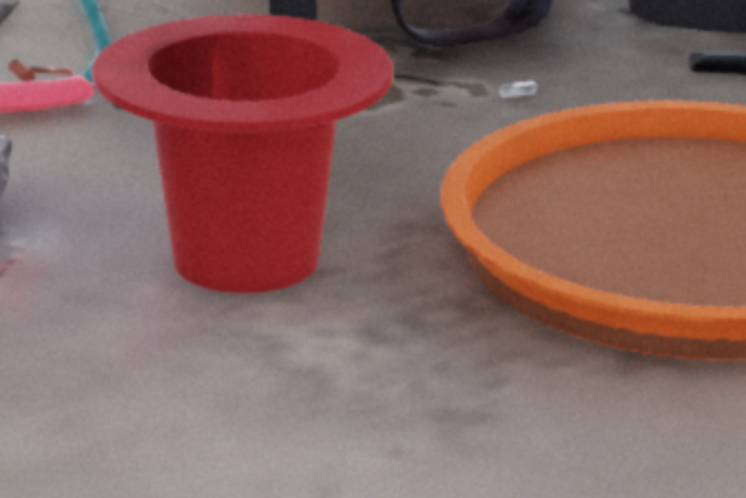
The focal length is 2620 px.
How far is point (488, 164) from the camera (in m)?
2.40
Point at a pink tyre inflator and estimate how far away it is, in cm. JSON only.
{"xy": [65, 87], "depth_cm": 256.4}
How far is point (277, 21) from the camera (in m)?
2.32
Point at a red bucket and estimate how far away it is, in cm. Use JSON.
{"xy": [249, 144], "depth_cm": 216.4}
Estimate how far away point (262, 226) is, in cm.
220.6
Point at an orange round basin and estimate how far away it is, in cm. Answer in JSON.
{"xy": [645, 273], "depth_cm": 225.5}
